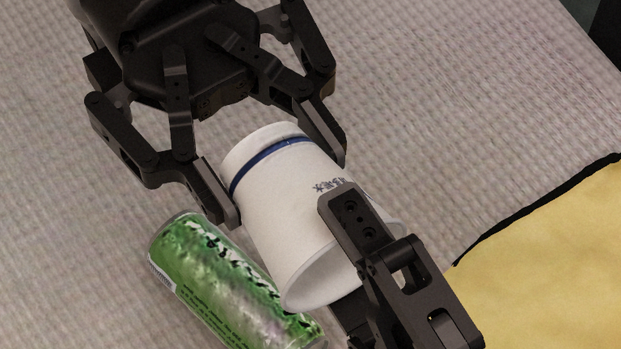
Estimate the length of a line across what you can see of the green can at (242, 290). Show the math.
True size ≈ 5.6 cm
Opposite edges: (207, 326), (263, 270)
Size in the image = sqrt((263 - 207)^2 + (326 - 270)^2) = 79 px
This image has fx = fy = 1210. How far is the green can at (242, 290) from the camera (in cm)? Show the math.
Depth = focal length * true size / size in the image = 1210 * 5.6 / 79 = 85.8 cm
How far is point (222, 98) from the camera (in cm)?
66.5
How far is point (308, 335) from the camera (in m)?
0.827
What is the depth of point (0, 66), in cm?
100.6
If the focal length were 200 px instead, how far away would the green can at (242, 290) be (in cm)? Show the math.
Depth = focal length * true size / size in the image = 200 * 5.6 / 79 = 14.2 cm
